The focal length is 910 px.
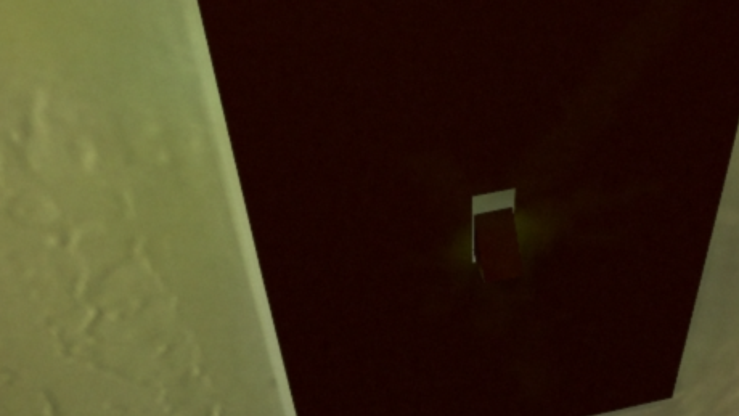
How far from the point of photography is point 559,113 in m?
0.137

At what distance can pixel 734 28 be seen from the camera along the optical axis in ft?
0.434

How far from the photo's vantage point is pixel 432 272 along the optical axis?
0.155m

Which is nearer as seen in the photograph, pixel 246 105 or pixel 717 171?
pixel 246 105

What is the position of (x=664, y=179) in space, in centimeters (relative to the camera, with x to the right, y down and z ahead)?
(4.9, -0.5, 15.1)

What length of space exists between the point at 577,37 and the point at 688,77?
21mm

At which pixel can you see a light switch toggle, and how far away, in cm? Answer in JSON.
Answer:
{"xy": [506, 262], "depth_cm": 15.0}

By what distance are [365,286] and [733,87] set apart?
6.6 cm

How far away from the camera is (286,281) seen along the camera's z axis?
0.150 m

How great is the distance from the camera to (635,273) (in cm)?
16.6

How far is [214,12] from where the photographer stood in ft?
0.375

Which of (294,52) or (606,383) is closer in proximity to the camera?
(294,52)

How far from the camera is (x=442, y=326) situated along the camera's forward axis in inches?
6.50

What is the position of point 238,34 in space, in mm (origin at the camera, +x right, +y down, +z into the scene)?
(-17, -22, 117)

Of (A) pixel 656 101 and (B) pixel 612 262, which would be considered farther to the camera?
(B) pixel 612 262

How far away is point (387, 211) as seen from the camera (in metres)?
0.143

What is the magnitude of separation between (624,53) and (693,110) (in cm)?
1.8

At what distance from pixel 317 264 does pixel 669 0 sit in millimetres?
66
